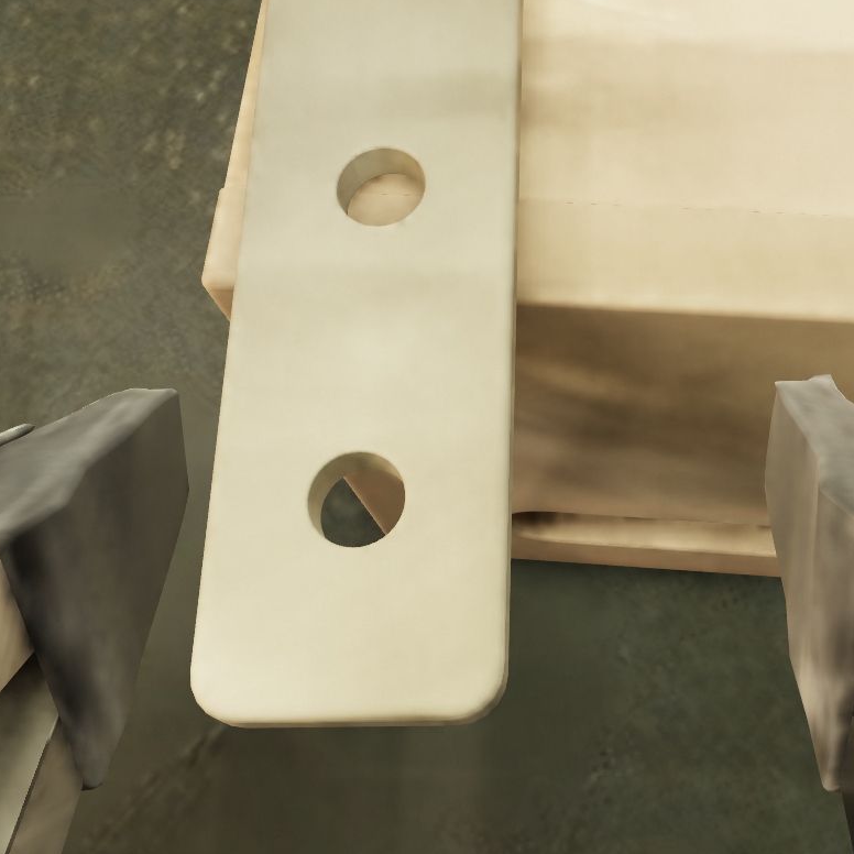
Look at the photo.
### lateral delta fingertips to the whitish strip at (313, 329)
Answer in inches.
My estimate is 0.8 inches to the left.

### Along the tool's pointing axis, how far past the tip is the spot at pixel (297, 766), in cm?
6.8 centimeters forward.

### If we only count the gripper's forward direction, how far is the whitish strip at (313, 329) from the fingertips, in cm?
I'd say 3.1 centimeters.

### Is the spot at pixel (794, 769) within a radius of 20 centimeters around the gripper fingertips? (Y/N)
Y

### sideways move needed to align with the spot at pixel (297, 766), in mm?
44 millimeters to the left or so.

